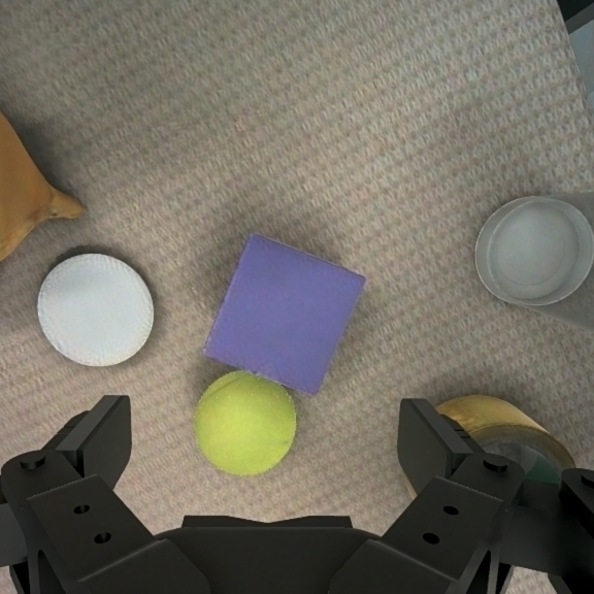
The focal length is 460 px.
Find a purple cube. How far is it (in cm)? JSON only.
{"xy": [281, 299], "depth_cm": 24.8}
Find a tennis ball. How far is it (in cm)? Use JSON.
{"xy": [243, 434], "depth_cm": 26.9}
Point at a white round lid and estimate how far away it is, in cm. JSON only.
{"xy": [95, 324], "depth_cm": 30.8}
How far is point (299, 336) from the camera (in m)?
0.252
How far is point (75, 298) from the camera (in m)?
0.304
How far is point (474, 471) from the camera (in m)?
0.099
